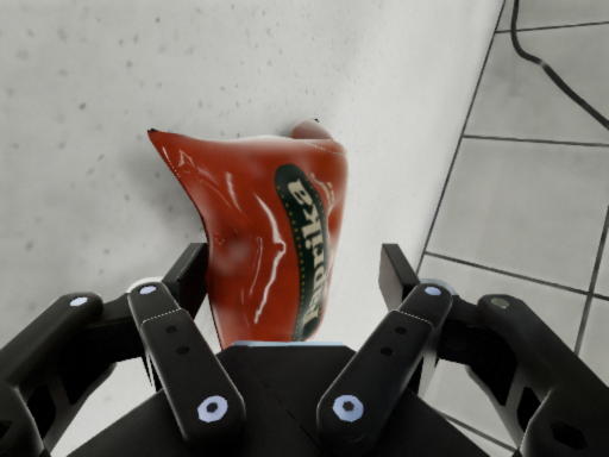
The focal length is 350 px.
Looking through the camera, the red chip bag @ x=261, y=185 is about 0.125 metres away.
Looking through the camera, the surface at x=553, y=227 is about 0.458 metres away.
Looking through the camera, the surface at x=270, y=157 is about 0.133 metres away.
